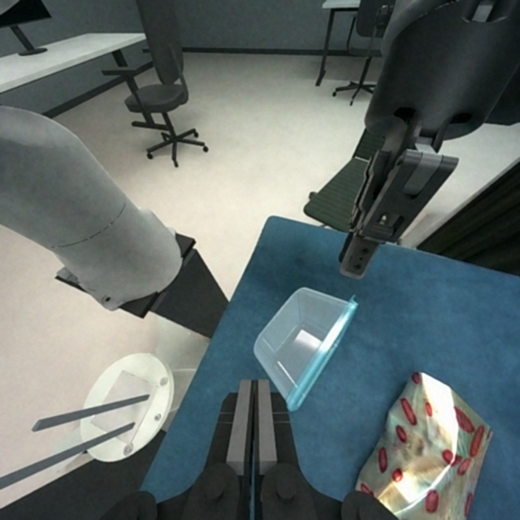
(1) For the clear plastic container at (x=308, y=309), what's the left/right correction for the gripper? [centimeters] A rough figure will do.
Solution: right by 5 cm
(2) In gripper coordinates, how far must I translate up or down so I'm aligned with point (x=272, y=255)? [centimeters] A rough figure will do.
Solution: up by 7 cm
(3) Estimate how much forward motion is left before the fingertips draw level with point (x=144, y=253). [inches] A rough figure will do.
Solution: 7 in
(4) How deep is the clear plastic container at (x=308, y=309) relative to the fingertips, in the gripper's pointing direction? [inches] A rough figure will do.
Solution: 4 in
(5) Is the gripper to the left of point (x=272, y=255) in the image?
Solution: yep
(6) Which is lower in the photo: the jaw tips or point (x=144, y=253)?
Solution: the jaw tips
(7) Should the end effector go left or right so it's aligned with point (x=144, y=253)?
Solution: left
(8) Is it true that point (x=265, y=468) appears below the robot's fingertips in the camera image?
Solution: yep
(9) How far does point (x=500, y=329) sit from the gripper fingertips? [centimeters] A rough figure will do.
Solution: 41 cm
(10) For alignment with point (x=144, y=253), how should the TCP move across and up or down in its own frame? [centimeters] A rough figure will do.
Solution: left by 17 cm, up by 8 cm
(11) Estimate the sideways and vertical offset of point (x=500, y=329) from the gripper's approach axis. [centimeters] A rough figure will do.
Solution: right by 37 cm, down by 4 cm
